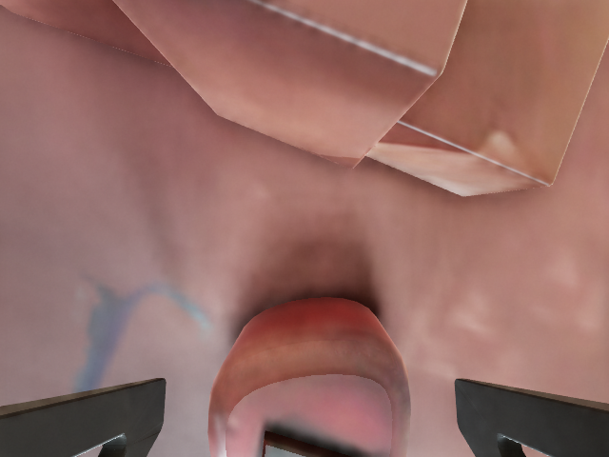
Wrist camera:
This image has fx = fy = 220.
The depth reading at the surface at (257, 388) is 5.5 centimeters.
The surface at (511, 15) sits 4.8 centimeters from the camera.
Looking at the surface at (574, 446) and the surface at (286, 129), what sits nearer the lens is the surface at (574, 446).
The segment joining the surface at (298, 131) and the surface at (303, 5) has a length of 3.7 centimeters.
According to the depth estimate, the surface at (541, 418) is 4.3 centimeters from the camera.
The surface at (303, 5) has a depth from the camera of 2.6 centimeters.
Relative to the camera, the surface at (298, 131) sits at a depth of 6.3 centimeters.
